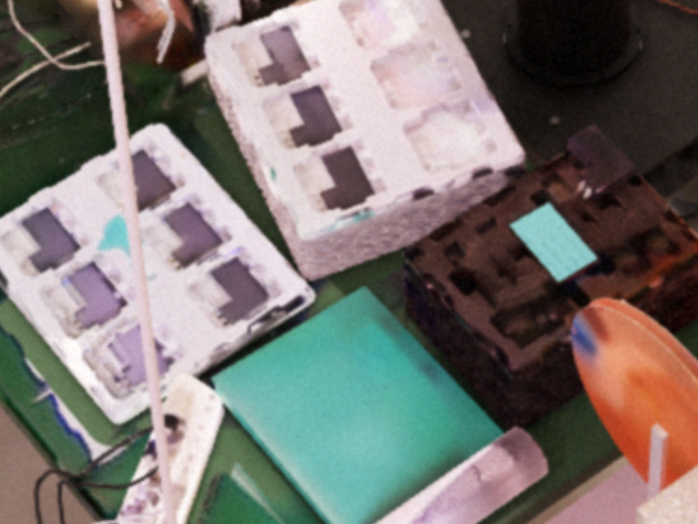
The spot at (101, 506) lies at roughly 12 ft from the camera.
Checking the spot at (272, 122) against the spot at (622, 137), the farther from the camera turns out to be the spot at (622, 137).
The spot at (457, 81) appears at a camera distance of 12 ft.
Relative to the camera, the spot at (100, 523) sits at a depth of 12 ft.
